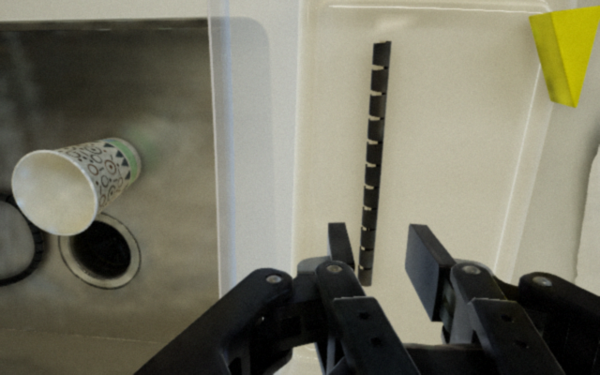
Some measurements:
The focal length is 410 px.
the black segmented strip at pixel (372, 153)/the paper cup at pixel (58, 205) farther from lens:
paper cup
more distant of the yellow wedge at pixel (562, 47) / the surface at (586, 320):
yellow wedge at pixel (562, 47)
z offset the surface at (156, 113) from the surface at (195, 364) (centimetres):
38.2
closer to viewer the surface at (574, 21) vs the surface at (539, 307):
surface at (539, 307)
